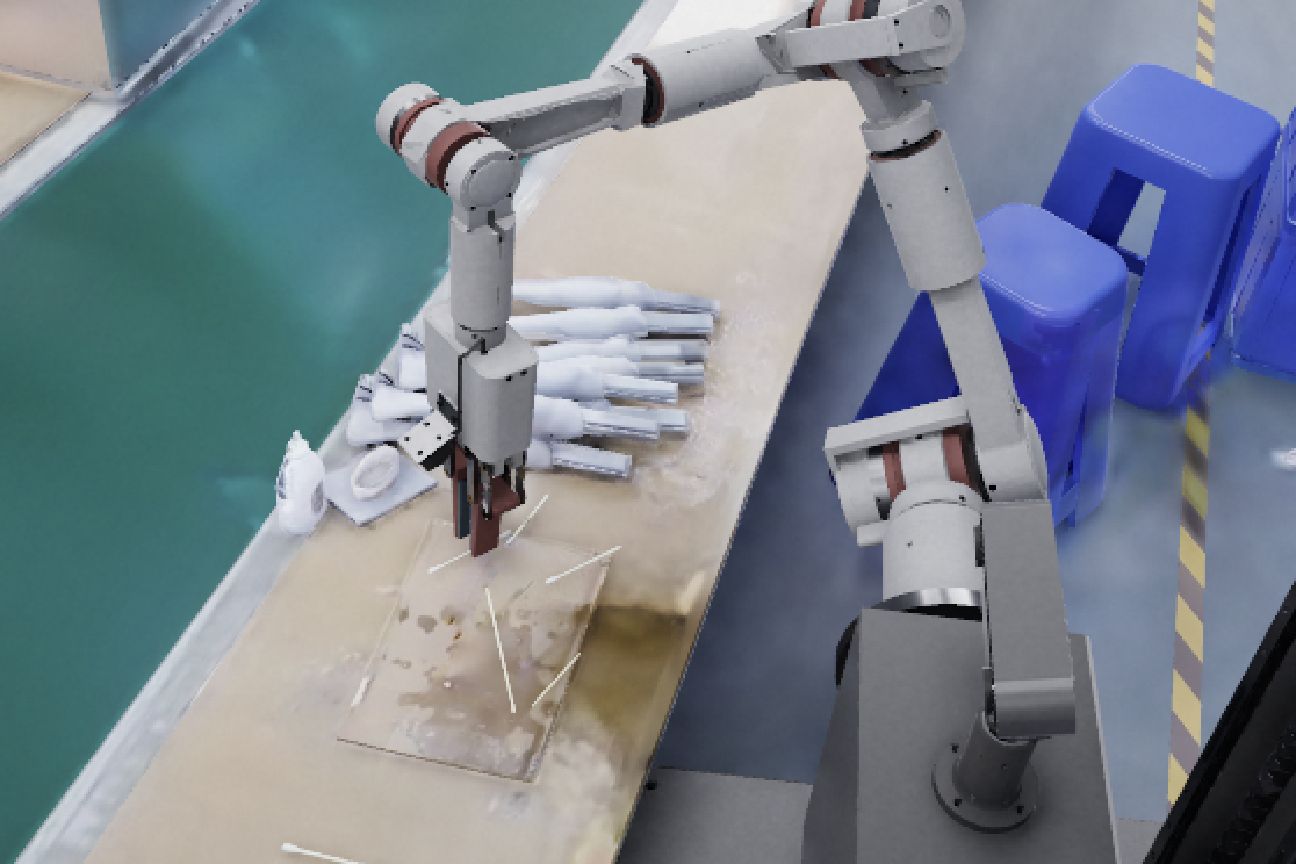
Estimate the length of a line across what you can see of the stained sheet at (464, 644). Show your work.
Physical size: about 13.6 cm
Endpoints: (390, 620), (568, 678)
Apparent size = sqrt((568 - 390)^2 + (678 - 620)^2) = 187 px
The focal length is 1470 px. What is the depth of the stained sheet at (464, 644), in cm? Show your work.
Distance = focal length * physical size / apparent size = 1470 * 13.6 / 187 = 106.9 cm
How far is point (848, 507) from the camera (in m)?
1.255
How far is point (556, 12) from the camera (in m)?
1.801
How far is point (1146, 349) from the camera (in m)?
2.506
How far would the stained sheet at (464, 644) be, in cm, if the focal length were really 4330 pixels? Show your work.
Distance = focal length * physical size / apparent size = 4330 * 13.6 / 187 = 314.9 cm
